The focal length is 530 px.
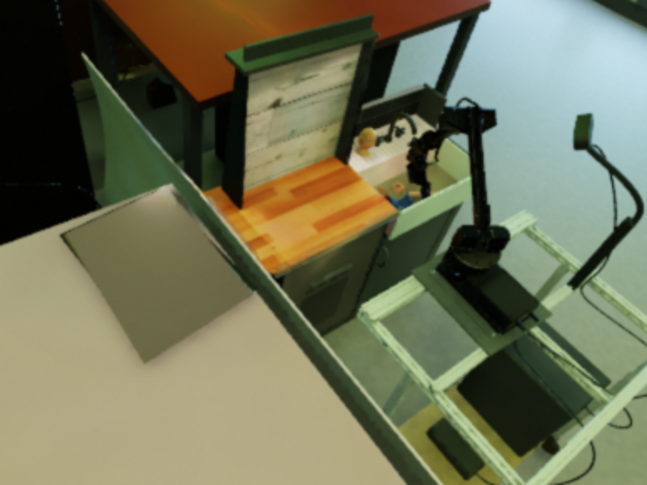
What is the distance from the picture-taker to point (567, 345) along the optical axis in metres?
1.31

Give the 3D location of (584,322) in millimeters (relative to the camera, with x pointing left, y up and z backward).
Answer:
(-901, -277, -1944)

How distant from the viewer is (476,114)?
110.4cm

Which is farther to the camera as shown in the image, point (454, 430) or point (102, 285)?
point (454, 430)

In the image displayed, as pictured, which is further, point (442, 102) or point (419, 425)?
point (442, 102)

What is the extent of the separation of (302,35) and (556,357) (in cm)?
82.1

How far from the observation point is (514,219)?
1.32 m

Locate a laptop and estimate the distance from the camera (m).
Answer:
(159,249), 0.922 m

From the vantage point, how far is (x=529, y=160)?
2.52 metres

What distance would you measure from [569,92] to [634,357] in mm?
1648

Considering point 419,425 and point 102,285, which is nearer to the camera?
point 102,285

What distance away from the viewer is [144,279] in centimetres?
87.6

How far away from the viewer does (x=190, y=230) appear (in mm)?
962

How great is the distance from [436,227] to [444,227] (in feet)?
0.17

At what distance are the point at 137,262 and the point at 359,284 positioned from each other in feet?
2.65

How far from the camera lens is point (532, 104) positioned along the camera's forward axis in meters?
2.84

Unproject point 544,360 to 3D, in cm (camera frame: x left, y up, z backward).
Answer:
(-50.1, -27.0, -127.2)

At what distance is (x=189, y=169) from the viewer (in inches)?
58.32
